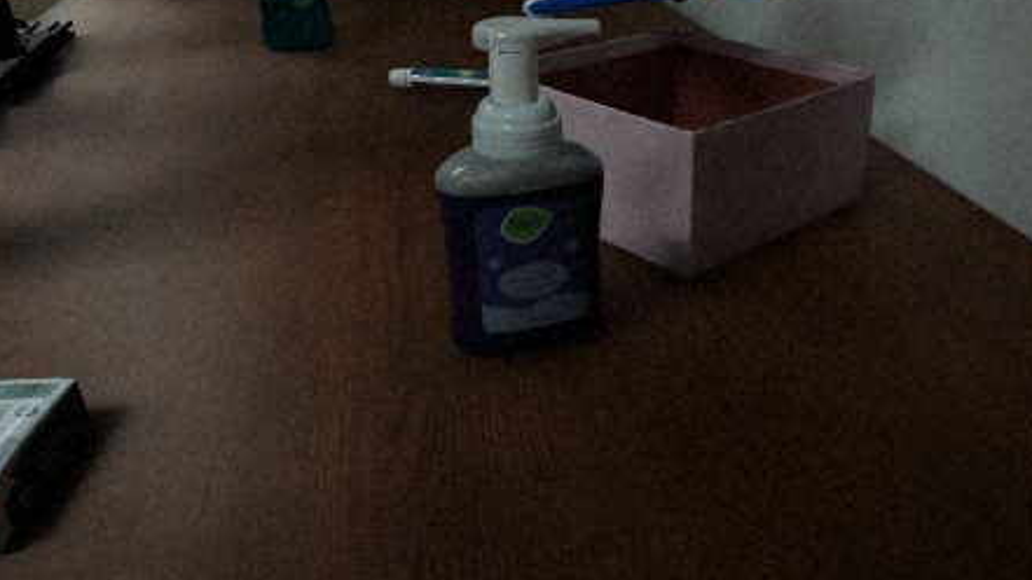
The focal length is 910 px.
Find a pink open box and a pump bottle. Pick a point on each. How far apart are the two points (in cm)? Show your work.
Pink open box: at (668, 99), depth ≈ 76.2 cm
Pump bottle: at (518, 272), depth ≈ 44.6 cm
Gap in the image plane ≈ 16.9 cm
Depth gap = 76.2 - 44.6 = 31.6 cm
Distance = √(gap in the image plane² + depth gap²) = √(16.9² + 31.6²) = 35.8 cm
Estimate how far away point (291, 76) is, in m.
0.94
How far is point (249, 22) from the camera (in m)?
1.15
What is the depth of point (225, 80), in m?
0.92
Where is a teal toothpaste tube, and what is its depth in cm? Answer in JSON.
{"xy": [429, 78], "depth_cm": 88.1}
